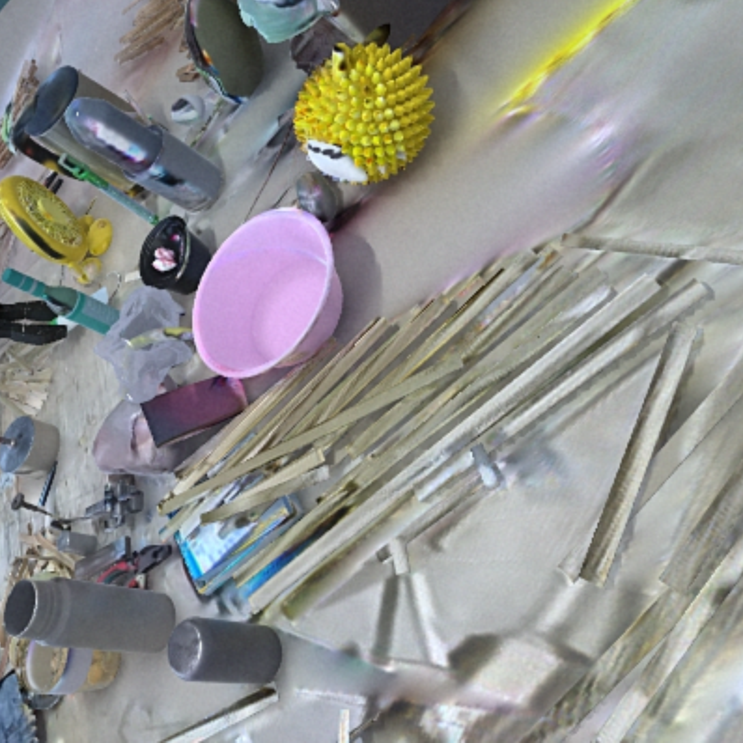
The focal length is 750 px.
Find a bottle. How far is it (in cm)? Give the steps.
Pixel: (88, 127)
Opposite edges: (83, 97), (152, 166)
Size in pixels = √((152 − 83)² + (166 − 97)²) = 98 px
True size ≈ 14.6 cm
Depth = focal length × true size ÷ size in pixels = 750 × 14.6 ÷ 98 = 111.7 cm
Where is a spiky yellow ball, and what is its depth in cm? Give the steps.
Pixel: (381, 114)
Opposite edges: (364, 44), (364, 184)
Size in pixels = 184 − 44 = 140 px
True size ≈ 18.4 cm
Depth = focal length × true size ÷ size in pixels = 750 × 18.4 ÷ 140 = 98.6 cm
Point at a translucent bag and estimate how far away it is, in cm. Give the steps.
Pixel: (140, 374)
Opposite edges: (118, 319), (169, 368)
Size in pixels = √((169 − 118)² + (368 − 319)²) = 71 px
True size ≈ 10.9 cm
Depth = focal length × true size ÷ size in pixels = 750 × 10.9 ÷ 71 = 115.1 cm
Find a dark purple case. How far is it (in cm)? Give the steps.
Pixel: (189, 400)
Opposite edges: (147, 427), (242, 386)
Size in pixels = √((242 − 147)² + (427 − 386)²) = 103 px
True size ≈ 14.3 cm
Depth = focal length × true size ÷ size in pixels = 750 × 14.3 ÷ 103 = 104.1 cm
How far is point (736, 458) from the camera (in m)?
0.652
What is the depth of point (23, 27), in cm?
228.4
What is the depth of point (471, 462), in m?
0.796
